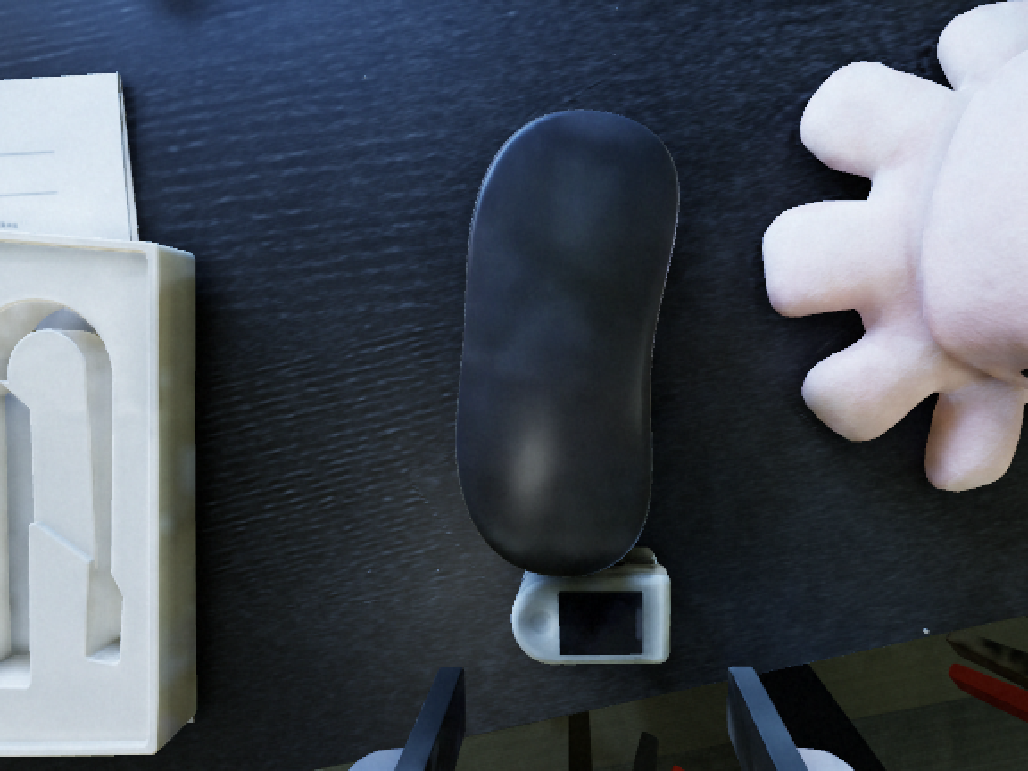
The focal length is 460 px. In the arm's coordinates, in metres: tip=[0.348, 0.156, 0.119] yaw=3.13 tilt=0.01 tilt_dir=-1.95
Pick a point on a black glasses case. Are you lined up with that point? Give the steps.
Black glasses case: pixel (534, 339)
Going straight down, the gripper lands at: (594, 628)
Error right in the picture ≈ -0.020 m
Error up in the picture ≈ 0.108 m
Picture right, in the arm's axes = (cos(yaw), sin(yaw)) = (cos(3.13), sin(3.13)) = (-1.000, 0.012)
Picture up, in the arm's axes = (-sin(yaw), cos(yaw)) = (-0.012, -1.000)
Move = error right × picture right + error up × picture up = -0.020 × (-1.000, 0.012) + 0.108 × (-0.012, -1.000) = (0.019, -0.108) m
Goal = tip + move = (0.348, 0.156) + (0.019, -0.108) = (0.367, 0.048) m
Distance to move = √(0.019² + (-0.108)²) = 0.110 m
Lined up (within 0.02 m)? 0.110 ≥ 0.02, so no
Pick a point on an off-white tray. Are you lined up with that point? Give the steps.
Off-white tray: pixel (100, 561)
Going straight down, the gripper lands at: (594, 628)
Error right in the picture ≈ -0.200 m
Error up in the picture ≈ 0.020 m
Picture right, in the arm's axes = (cos(yaw), sin(yaw)) = (cos(3.13), sin(3.13)) = (-1.000, 0.012)
Picture up, in the arm's axes = (-sin(yaw), cos(yaw)) = (-0.012, -1.000)
Move = error right × picture right + error up × picture up = -0.200 × (-1.000, 0.012) + 0.020 × (-0.012, -1.000) = (0.200, -0.022) m
Goal = tip + move = (0.348, 0.156) + (0.200, -0.022) = (0.548, 0.134) m
Distance to move = √(0.200² + (-0.022)²) = 0.201 m
Lined up (within 0.02 m)? 0.201 ≥ 0.02, so no
